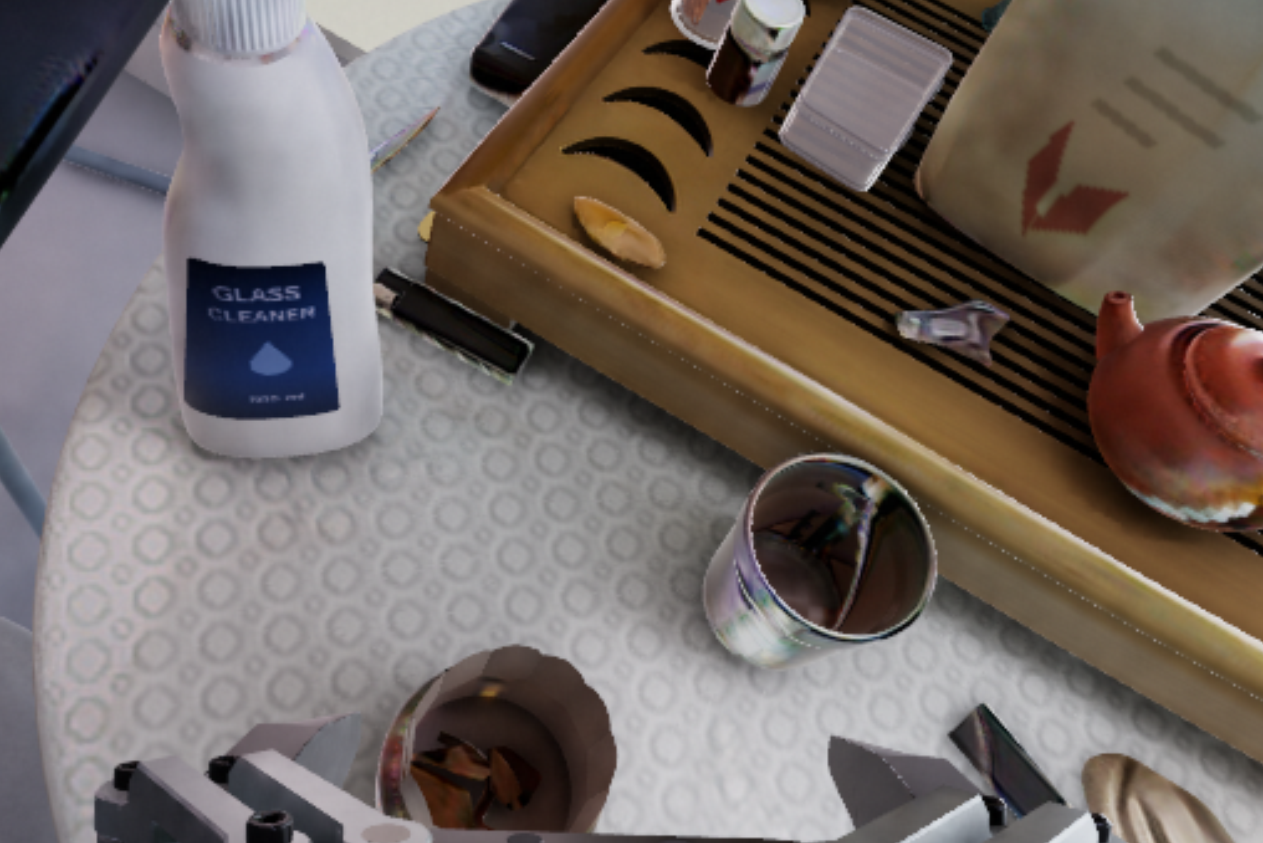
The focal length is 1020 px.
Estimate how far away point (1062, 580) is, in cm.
38.0
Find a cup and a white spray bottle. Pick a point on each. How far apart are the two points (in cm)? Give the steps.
Cup: pixel (824, 520), depth ≈ 40.9 cm
White spray bottle: pixel (257, 140), depth ≈ 25.5 cm
Offset across the image ≈ 21.6 cm
Depth offset = 40.9 − 25.5 = 15.4 cm
Distance = √(offset across the image² + depth offset²) = √(21.6² + 15.4²) = 26.5 cm
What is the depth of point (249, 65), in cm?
23.7
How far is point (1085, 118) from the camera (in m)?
0.38
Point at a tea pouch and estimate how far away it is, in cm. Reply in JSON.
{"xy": [1212, 16], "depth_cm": 34.4}
